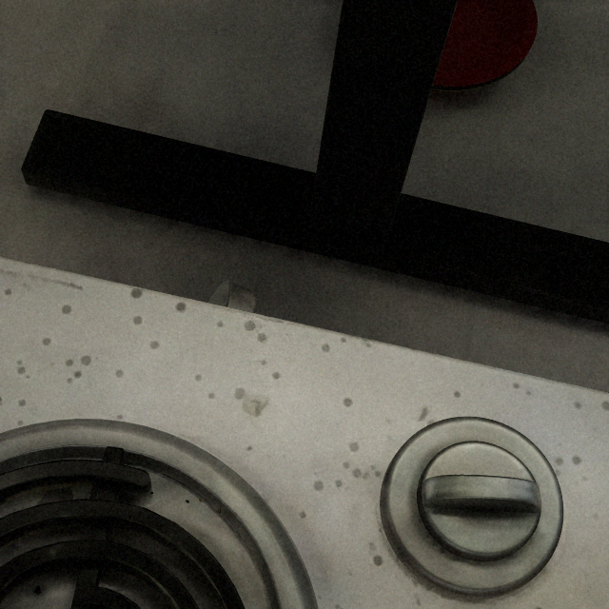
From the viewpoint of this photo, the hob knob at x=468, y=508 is 31 cm away.
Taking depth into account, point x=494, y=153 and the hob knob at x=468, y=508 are 79 cm apart.
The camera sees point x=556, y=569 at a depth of 32 cm.
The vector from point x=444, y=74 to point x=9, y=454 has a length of 81 cm.
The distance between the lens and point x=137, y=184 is 97 cm.
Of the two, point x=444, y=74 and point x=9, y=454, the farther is point x=444, y=74.
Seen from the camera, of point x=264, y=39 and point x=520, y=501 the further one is point x=264, y=39.
